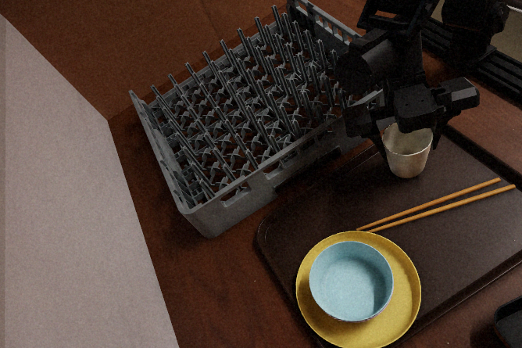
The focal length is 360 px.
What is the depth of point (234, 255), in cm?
68.2
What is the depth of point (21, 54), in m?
0.761
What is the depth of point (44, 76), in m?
0.813
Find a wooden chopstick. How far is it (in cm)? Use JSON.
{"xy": [500, 191], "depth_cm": 56.0}
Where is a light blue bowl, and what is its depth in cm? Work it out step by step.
Pixel: (355, 291)
Edges: (322, 309), (379, 252)
Span in pixels = sqrt((379 - 322)^2 + (309 - 252)^2) = 81 px
Actual span: about 11.9 cm
Depth = focal length * actual span / span in pixels = 360 * 11.9 / 81 = 52.9 cm
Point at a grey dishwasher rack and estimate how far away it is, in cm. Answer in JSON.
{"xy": [244, 205], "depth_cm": 68.9}
